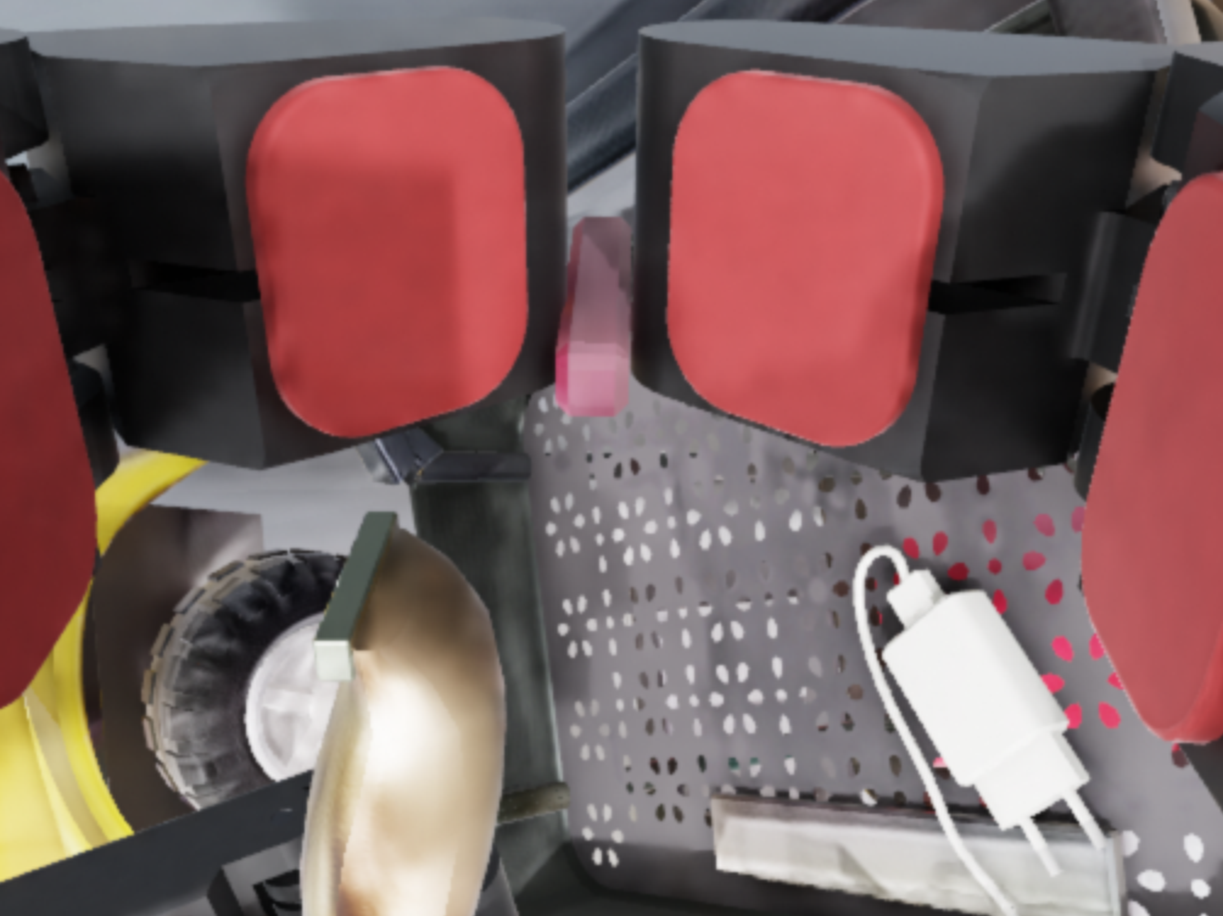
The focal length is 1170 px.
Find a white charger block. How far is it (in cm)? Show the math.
Position in the image: (970, 673)
Opposite edges: (950, 770), (1055, 701)
Span in pixels = sqrt((1055 - 950)**2 + (770 - 701)**2) = 126 px
Actual span ~ 3.8 cm
Distance = focal length * actual span / span in pixels = 1170 * 3.8 / 126 = 35.3 cm
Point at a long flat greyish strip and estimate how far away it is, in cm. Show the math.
Position in the image: (814, 841)
Opposite edges: (853, 894), (868, 803)
Span in pixels = sqrt((868 - 853)**2 + (894 - 803)**2) = 92 px
Actual span ~ 3.3 cm
Distance = focal length * actual span / span in pixels = 1170 * 3.3 / 92 = 42.0 cm
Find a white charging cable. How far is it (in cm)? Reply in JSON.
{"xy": [924, 590], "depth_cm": 37.1}
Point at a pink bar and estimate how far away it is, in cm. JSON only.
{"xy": [593, 298], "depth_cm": 13.7}
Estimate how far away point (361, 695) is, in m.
0.188
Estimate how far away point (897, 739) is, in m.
0.402
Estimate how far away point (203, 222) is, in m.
0.107
